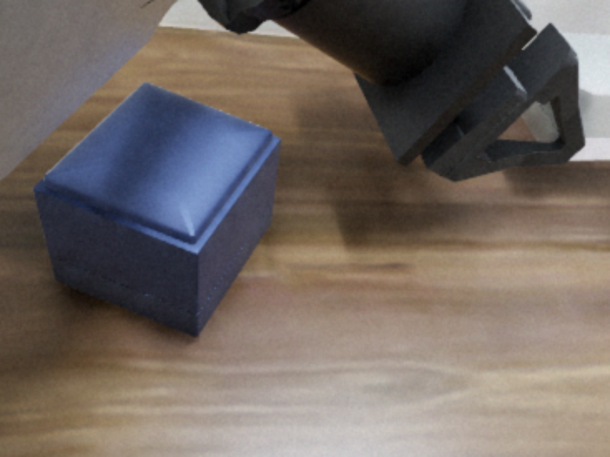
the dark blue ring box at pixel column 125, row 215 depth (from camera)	22 cm
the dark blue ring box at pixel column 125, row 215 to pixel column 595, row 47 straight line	23 cm
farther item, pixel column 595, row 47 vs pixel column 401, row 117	pixel column 595, row 47
